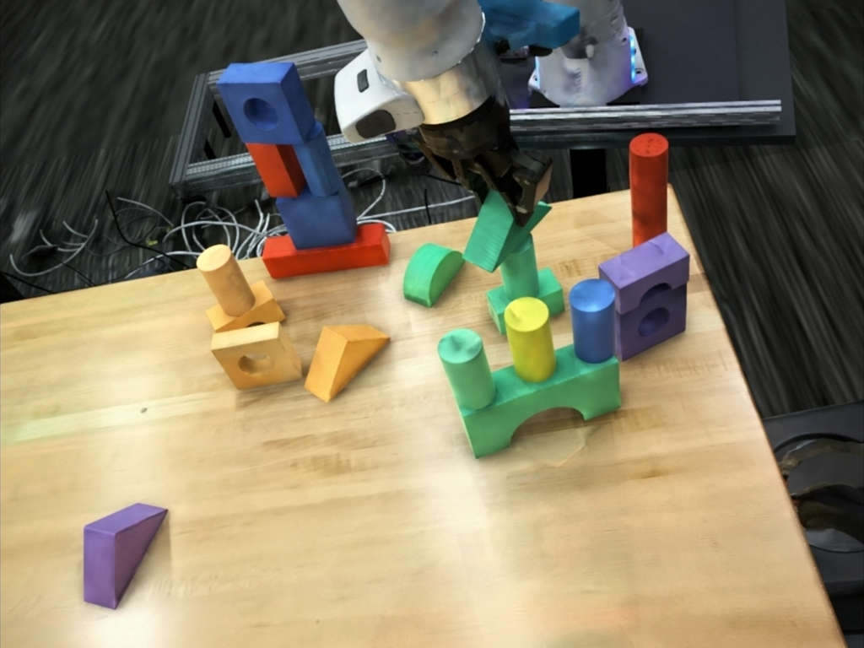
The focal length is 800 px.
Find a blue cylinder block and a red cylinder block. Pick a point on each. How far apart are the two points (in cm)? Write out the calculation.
Blue cylinder block: at (598, 337), depth ≈ 69.2 cm
Red cylinder block: at (655, 172), depth ≈ 78.7 cm
Gap across the image ≈ 17.9 cm
Depth gap = 78.7 - 69.2 = 9.5 cm
Straight-line distance = √(gap across the image² + depth gap²) = √(17.9² + 9.5²) = 20.3 cm
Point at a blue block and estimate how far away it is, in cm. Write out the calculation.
Pixel: (283, 89)
Edges: (224, 103), (309, 103)
Apparent size = 309 - 224 = 85 px
Physical size ≈ 8.7 cm
Distance from the camera = focal length × physical size / apparent size = 800 × 8.7 / 85 = 81.9 cm
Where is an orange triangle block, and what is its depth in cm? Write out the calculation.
Pixel: (347, 358)
Edges: (304, 387), (365, 324)
Apparent size = √((365 - 304)² + (387 - 324)²) = 88 px
Physical size ≈ 9.9 cm
Distance from the camera = focal length × physical size / apparent size = 800 × 9.9 / 88 = 90.0 cm
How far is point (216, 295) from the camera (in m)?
0.88
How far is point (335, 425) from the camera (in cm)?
83.0
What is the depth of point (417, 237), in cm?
99.0
